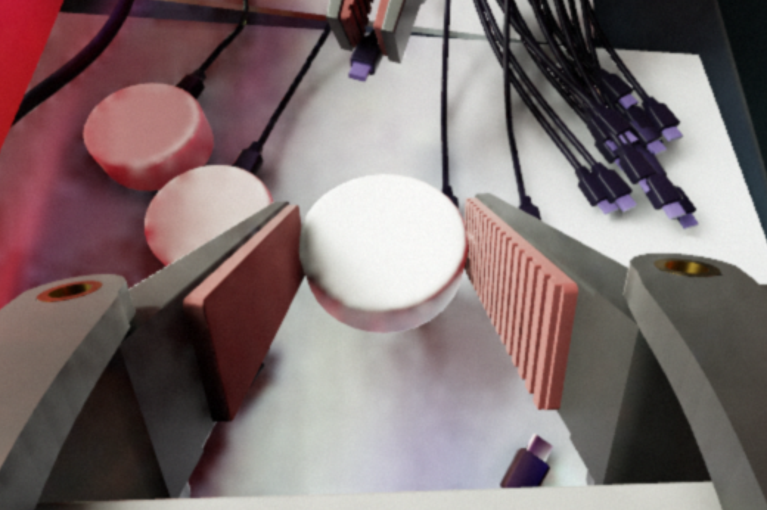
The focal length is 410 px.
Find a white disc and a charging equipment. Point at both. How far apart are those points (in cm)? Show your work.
White disc: at (388, 238), depth ~ 11.8 cm
Charging equipment: at (621, 123), depth ~ 18.4 cm
Offset in the image plane ~ 12.0 cm
Depth offset = 18.4 - 11.8 = 6.6 cm
Straight-line distance = sqrt(offset in the image plane**2 + depth offset**2) = sqrt(12.0**2 + 6.6**2) = 13.7 cm
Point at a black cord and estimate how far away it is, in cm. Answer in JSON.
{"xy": [214, 56], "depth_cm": 20.4}
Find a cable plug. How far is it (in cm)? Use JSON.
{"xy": [372, 58], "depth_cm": 15.0}
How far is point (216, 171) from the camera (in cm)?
16.7
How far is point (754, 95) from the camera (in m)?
1.212
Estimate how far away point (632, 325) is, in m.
0.044
